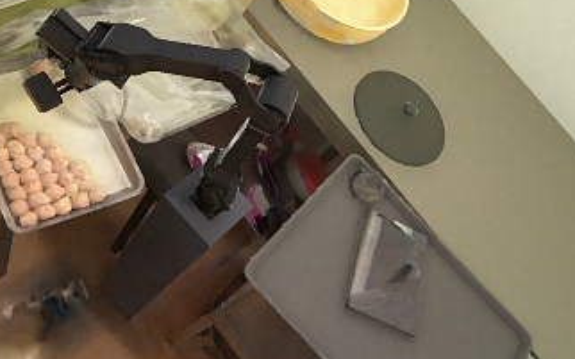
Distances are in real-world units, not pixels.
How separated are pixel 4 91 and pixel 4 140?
0.367 feet

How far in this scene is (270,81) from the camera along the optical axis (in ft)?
2.778

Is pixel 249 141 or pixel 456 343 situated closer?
pixel 249 141

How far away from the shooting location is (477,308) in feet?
4.288

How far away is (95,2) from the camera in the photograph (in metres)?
1.164

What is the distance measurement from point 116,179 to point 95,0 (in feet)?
1.305

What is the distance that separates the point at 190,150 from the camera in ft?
4.609

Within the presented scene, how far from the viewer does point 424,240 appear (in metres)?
1.293

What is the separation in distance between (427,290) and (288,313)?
35.6 centimetres

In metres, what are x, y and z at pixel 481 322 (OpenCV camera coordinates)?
(0.435, 0.321, 1.294)

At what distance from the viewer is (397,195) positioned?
4.291 feet

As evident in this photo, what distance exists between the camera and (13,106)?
1.039 meters

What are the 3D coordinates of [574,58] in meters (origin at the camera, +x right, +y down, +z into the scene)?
(0.834, -0.356, 1.653)

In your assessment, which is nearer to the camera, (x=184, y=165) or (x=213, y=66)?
(x=213, y=66)

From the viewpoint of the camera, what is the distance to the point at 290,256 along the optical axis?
3.730 ft

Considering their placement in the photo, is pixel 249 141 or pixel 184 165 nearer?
pixel 249 141

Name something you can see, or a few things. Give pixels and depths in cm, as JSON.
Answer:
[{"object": "shallow rectangular tray", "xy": [136, 188], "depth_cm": 106.1}]

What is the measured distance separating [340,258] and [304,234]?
0.302ft
